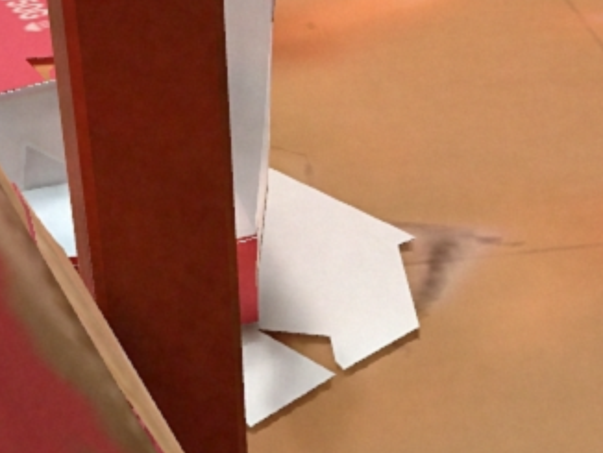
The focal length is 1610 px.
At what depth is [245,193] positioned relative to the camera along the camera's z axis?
31.29 inches

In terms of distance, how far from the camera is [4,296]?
0.949 ft

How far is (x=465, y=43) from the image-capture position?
1.121 m

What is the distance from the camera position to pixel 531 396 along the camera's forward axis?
76.7 centimetres

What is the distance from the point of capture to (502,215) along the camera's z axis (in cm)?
91.7

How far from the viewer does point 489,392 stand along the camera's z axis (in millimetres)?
770

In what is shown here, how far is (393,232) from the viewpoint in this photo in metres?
0.893

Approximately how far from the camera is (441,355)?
2.619 ft
